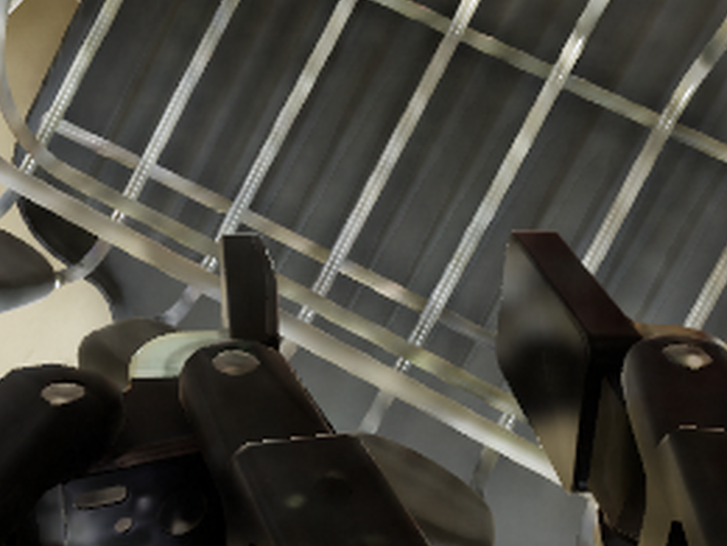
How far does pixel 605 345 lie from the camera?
13.9cm

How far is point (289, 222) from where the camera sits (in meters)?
0.35

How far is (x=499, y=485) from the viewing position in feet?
1.15

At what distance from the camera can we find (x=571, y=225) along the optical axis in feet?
1.15

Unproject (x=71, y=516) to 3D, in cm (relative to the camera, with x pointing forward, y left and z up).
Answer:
(11.3, 2.9, -2.5)

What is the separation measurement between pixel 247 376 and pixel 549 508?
24.7 centimetres

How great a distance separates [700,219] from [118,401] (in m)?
0.26

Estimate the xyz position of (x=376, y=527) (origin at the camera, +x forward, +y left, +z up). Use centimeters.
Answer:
(9.2, -0.1, -2.0)

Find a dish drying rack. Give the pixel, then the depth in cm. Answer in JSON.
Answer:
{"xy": [6, 273], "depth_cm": 25.9}

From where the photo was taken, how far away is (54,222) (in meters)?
0.36

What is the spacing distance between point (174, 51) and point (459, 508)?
0.572ft

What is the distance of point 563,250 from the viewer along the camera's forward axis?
164mm

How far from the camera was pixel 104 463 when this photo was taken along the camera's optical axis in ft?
0.37

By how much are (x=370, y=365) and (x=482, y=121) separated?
12.4cm

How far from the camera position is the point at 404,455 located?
0.28m
